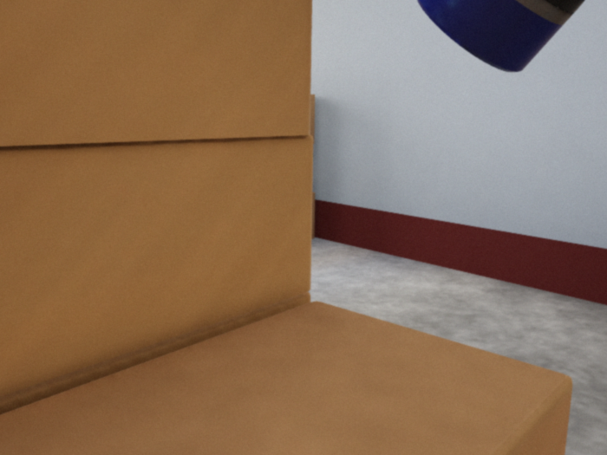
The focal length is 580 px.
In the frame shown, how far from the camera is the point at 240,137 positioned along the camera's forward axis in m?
0.214

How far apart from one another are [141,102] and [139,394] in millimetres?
88

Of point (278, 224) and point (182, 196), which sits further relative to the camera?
point (278, 224)

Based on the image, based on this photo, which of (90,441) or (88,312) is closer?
(90,441)

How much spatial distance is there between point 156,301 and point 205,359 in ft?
0.091

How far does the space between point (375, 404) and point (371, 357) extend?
0.031 meters

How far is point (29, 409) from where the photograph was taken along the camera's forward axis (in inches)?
6.14

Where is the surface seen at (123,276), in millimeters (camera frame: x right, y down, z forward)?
(-58, 16, 188)

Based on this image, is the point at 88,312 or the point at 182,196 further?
the point at 182,196

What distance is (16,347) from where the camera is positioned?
165 millimetres

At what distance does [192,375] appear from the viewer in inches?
6.94

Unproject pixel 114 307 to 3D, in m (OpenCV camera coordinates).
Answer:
(-0.061, 0.026, 0.187)

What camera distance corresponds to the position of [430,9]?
256mm

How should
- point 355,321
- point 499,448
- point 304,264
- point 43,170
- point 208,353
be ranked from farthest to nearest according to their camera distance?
point 304,264
point 355,321
point 208,353
point 43,170
point 499,448

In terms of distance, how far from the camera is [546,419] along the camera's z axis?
0.161 metres

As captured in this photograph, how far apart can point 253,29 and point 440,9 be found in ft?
0.300

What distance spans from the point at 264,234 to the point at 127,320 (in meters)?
0.066

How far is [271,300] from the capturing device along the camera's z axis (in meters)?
0.242

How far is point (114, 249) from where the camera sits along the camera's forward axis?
184 millimetres

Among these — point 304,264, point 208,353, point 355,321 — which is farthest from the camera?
point 304,264

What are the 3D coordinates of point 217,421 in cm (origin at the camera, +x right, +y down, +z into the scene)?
(-2.3, 5.1, 15.1)

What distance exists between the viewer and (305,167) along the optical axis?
0.246 metres

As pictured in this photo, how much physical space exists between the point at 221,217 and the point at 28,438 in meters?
0.099
